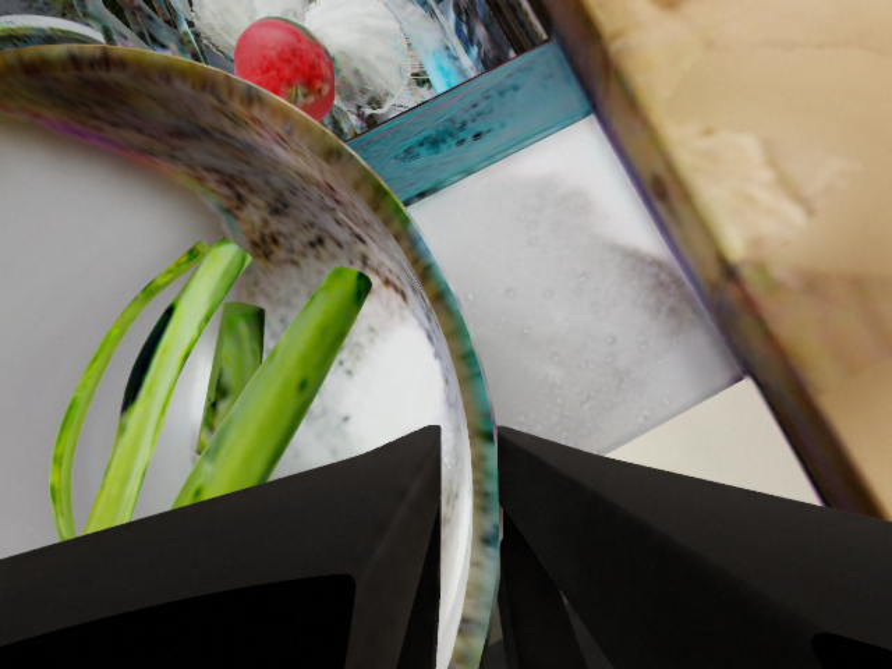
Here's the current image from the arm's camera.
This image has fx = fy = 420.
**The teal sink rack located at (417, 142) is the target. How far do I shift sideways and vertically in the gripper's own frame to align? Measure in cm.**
Move 1.4 cm to the left and 7.1 cm up.

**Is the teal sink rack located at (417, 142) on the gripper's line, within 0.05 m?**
Nope.

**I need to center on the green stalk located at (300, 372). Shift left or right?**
I'd say left.

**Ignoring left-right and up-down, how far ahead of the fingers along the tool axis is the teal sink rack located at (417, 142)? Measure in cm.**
Close to 9.9 cm.

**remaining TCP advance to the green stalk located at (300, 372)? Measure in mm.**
Roughly 25 mm.

